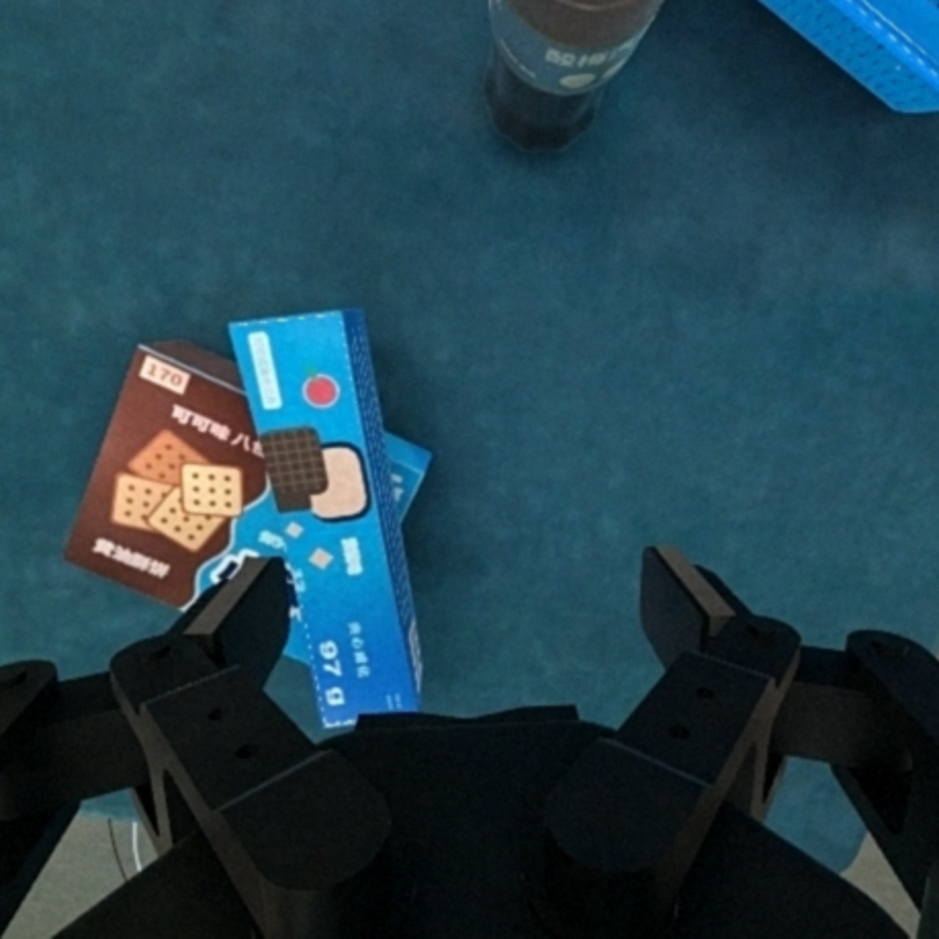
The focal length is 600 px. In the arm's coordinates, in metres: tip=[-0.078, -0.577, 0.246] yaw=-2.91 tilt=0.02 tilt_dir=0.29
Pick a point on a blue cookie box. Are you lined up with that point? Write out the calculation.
Blue cookie box: at (330, 395)
Where the gripper would land: (472, 414)
Offset right in the picture ~ -0.066 m
Offset up in the picture ~ 0.026 m
Picture right, in the arm's axes = (cos(yaw), sin(yaw)) = (cos(-2.91), sin(-2.91)) = (-0.973, -0.230)
Picture up, in the arm's axes = (-sin(yaw), cos(yaw)) = (0.230, -0.973)
Move = offset right * picture right + offset up * picture up = -0.066 * (-0.973, -0.230) + 0.026 * (0.230, -0.973) = (0.070, -0.010) m
Target = tip + move = (-0.078, -0.577) + (0.070, -0.010) = (-0.008, -0.587) m
Distance to move = sqrt(0.070**2 + (-0.010)**2) = 0.071 m
Lined up (within 0.02 m)? 0.071 >= 0.02, so no
